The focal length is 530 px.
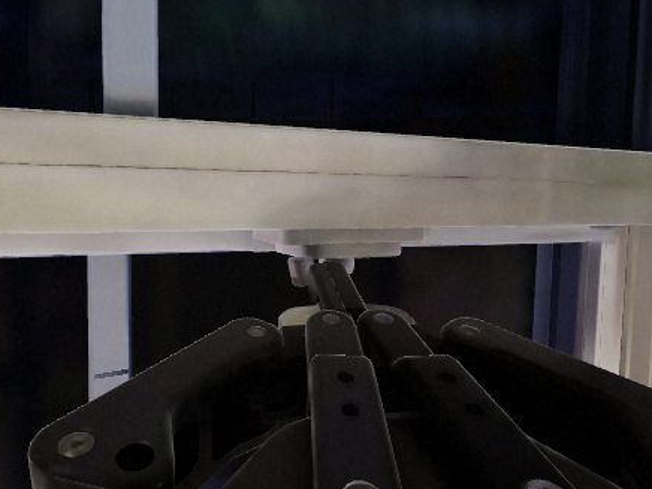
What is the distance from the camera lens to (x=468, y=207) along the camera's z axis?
209 mm

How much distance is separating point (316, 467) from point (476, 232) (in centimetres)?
20.2

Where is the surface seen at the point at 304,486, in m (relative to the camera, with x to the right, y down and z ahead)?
(-0.004, 0.037, 0.081)

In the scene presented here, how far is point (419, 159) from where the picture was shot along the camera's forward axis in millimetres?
195

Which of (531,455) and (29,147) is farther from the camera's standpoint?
(29,147)

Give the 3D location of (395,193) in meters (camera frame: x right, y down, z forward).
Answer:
(0.023, -0.018, 0.191)

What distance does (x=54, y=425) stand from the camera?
0.082 meters

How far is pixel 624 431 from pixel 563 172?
0.491ft

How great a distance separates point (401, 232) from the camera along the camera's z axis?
20.0 centimetres

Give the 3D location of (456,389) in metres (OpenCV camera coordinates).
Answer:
(0.022, 0.025, 0.098)

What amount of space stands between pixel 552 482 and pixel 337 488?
0.101 ft

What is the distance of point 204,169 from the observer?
6.06 inches

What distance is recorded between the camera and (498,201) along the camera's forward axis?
21.6 cm

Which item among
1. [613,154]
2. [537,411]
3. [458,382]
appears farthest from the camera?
[613,154]

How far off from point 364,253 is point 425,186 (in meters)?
0.033

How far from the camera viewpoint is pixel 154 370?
3.94 inches

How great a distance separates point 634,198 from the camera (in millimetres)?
259

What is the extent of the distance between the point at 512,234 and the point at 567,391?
17.3 centimetres

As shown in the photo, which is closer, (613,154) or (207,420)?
(207,420)

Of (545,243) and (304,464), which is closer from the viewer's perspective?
(304,464)

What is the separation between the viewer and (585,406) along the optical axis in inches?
4.36

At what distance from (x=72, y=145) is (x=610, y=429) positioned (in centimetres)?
13.8

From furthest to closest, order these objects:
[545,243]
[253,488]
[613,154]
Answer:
[545,243] → [613,154] → [253,488]
